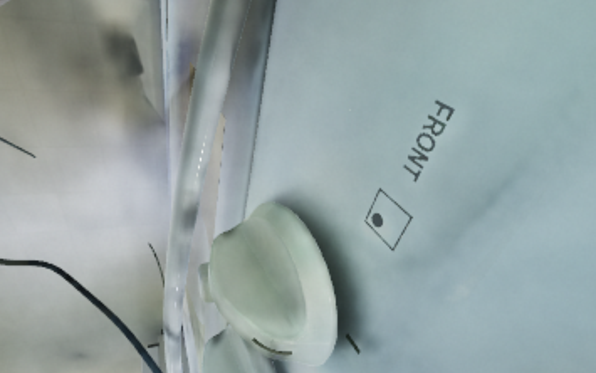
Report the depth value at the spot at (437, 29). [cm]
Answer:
6.5 centimetres
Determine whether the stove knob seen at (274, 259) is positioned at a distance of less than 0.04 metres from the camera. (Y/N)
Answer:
N
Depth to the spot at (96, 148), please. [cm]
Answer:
83.3 centimetres
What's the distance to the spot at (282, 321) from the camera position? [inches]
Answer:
3.4 inches
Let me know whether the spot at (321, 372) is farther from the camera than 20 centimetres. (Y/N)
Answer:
N
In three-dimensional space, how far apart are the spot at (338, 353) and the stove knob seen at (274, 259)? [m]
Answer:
0.036 metres
